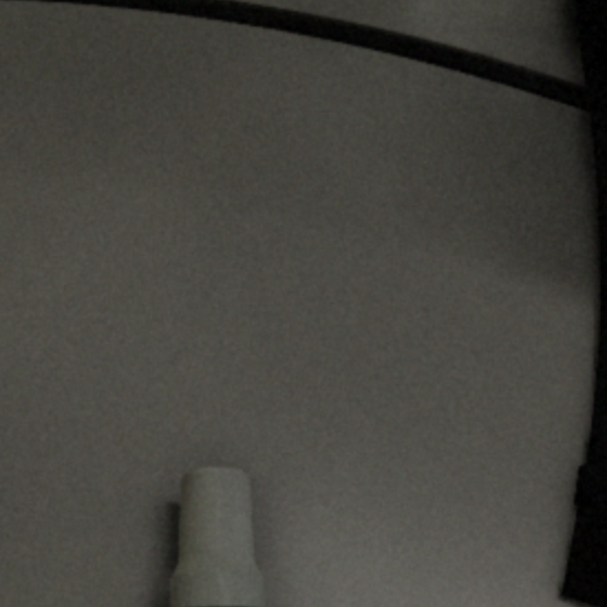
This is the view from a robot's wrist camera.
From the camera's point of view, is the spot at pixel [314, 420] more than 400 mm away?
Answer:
nope
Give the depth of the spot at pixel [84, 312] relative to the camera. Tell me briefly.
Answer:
218 mm or so.
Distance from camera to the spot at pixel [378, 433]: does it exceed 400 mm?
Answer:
nope
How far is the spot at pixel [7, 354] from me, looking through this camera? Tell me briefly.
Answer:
Maybe 207 mm.
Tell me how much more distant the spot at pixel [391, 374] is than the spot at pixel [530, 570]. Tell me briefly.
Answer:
Around 32 mm deeper.
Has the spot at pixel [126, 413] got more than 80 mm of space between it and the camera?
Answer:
yep
